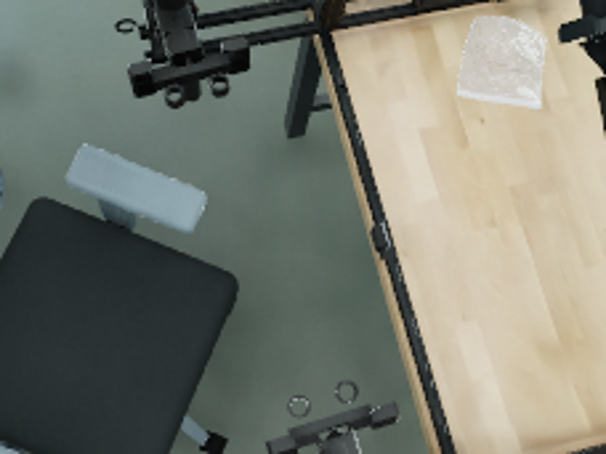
Seen from the camera, the clear plastic bag located at [503, 67] lies at a depth of 1.41 meters.
Side to side, the width of the clear plastic bag located at [503, 67] is about 0.15 meters.
